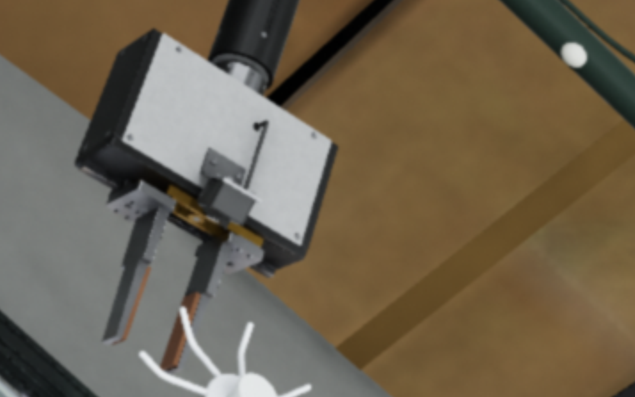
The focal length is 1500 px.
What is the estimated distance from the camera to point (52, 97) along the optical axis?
8.145 feet

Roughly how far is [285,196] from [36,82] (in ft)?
5.40

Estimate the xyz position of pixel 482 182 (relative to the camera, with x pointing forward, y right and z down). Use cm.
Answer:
(235.4, 26.1, -2.5)

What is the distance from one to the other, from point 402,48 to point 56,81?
59.7cm

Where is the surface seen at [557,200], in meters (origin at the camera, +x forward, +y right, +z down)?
(2.334, 0.377, 0.003)

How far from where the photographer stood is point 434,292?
248.3cm

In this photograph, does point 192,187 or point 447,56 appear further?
point 447,56

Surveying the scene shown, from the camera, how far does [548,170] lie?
7.589 ft

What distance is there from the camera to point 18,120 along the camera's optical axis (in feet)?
7.85

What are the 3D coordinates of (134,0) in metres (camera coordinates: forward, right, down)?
(2.360, -0.288, -0.311)

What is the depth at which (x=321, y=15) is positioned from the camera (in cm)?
233.0

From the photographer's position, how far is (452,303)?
8.166 feet

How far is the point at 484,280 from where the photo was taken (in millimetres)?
2449

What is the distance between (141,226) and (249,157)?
0.259ft

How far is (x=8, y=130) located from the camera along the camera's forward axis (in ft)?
7.75

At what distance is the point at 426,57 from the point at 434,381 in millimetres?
620

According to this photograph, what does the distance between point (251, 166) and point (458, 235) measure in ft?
5.12

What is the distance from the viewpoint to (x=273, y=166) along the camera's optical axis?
90.2cm

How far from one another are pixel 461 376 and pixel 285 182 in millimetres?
1709
